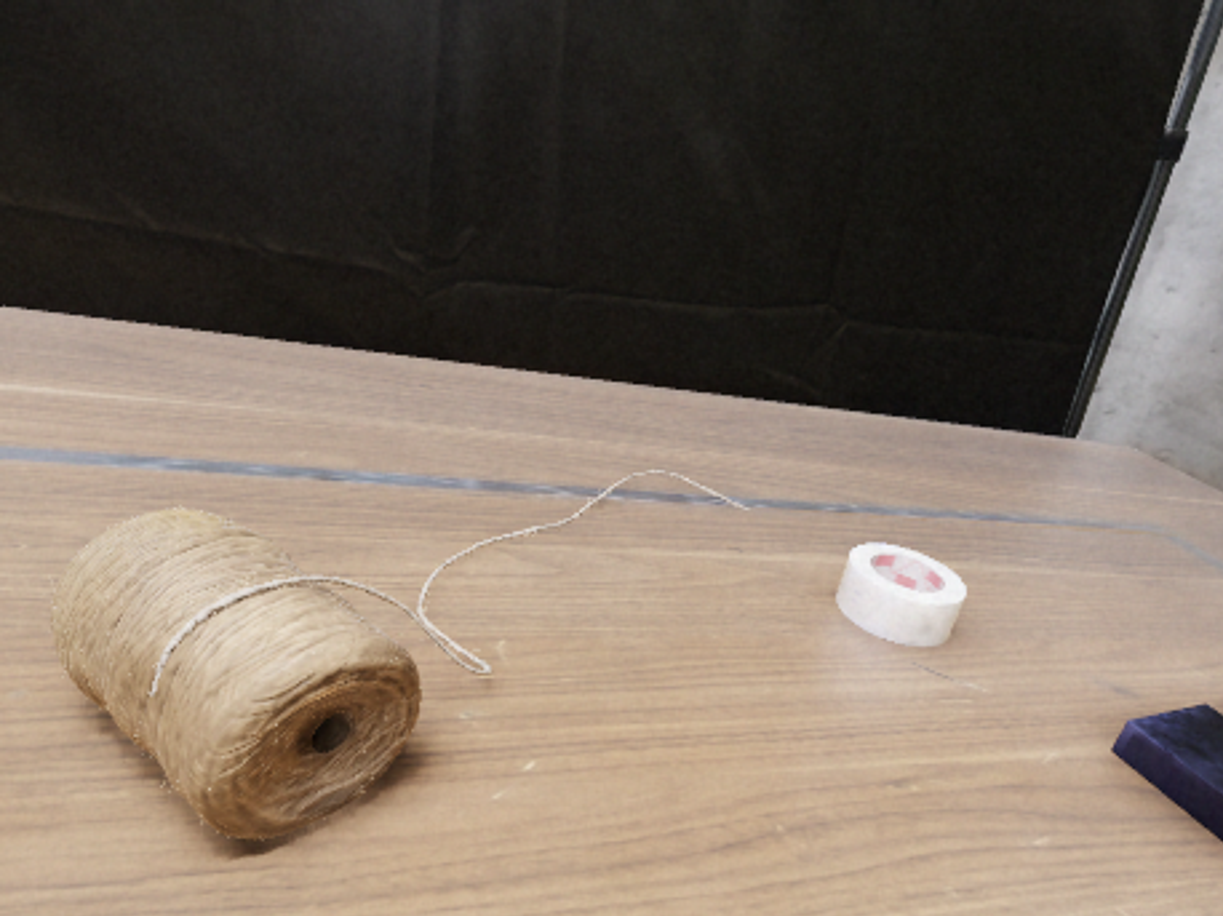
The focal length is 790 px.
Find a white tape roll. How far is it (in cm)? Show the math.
Pixel: (882, 604)
Edges: (842, 576), (958, 615)
Apparent size = √((958 - 842)² + (615 - 576)²) = 122 px
Actual size ≈ 6.4 cm
Distance = focal length · actual size / apparent size = 790 · 6.4 / 122 = 41.4 cm
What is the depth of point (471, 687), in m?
0.321
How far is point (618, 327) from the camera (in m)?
0.746
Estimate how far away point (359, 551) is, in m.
0.396
